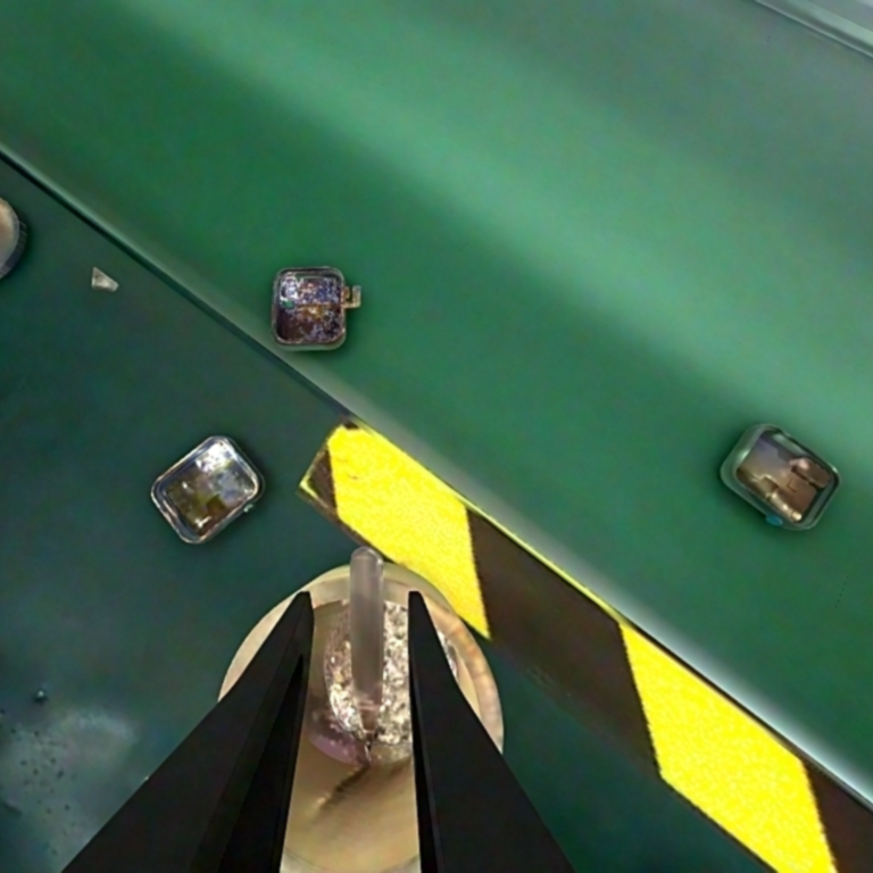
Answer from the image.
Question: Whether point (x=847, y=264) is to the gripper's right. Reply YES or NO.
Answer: YES.

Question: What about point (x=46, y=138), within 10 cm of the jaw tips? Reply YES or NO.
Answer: NO.

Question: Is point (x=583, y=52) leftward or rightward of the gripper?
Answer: right

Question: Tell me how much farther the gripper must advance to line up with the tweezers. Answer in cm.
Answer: 0.8

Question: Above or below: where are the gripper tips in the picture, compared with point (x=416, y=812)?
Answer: Above.

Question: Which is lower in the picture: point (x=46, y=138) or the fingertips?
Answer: The fingertips.

